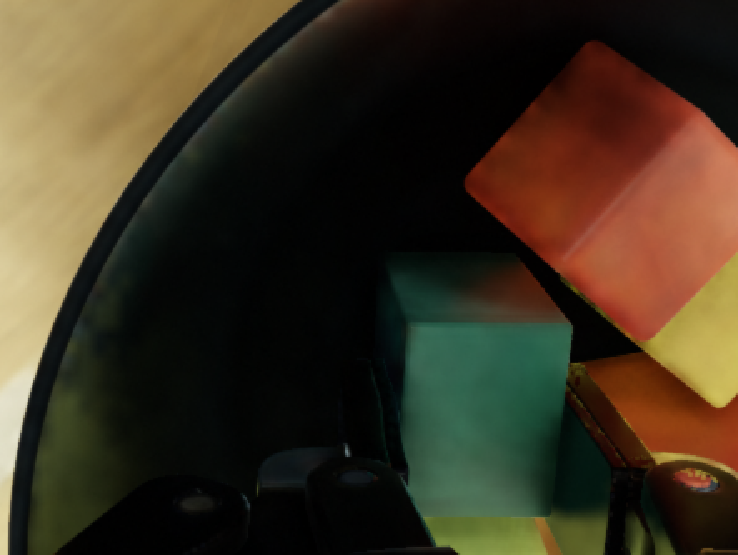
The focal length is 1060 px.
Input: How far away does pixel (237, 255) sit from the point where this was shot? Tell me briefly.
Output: Roughly 6.6 in.
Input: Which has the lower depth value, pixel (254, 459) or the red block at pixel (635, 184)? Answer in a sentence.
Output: It's the red block at pixel (635, 184).
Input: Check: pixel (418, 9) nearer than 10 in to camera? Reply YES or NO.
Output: YES
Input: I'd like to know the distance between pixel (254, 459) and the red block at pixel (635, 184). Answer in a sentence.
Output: It's about 3.3 in.
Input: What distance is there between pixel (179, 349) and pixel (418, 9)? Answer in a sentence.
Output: They're about 2.5 in apart.
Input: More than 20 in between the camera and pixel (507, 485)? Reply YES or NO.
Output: NO
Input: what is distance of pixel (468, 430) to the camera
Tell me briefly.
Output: Roughly 6.0 in from the viewpoint.
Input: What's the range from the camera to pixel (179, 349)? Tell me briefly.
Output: Somewhere near 6.5 in.
